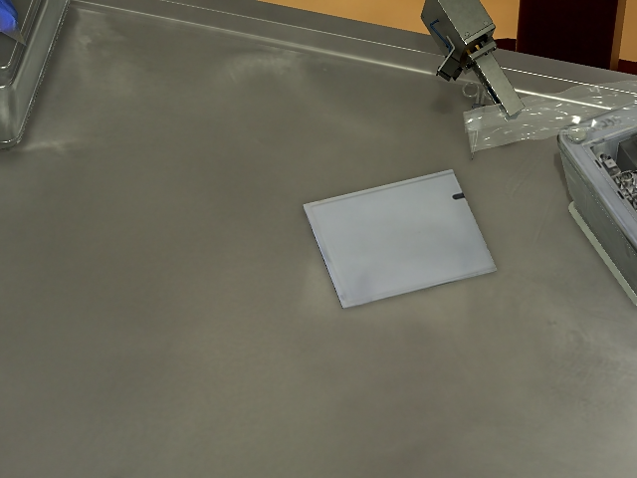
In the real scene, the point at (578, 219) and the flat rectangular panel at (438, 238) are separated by 0.2 metres, point to point.
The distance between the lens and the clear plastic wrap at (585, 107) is 2.9 metres.
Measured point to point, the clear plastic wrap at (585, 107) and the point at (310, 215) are 0.4 metres apart.
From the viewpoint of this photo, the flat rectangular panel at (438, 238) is 3.0 metres away.
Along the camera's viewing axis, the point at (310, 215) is 3.0 metres out.
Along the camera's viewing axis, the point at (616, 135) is 2.9 metres out.
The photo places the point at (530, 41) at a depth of 3.4 metres.
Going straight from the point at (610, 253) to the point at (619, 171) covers 0.1 metres.
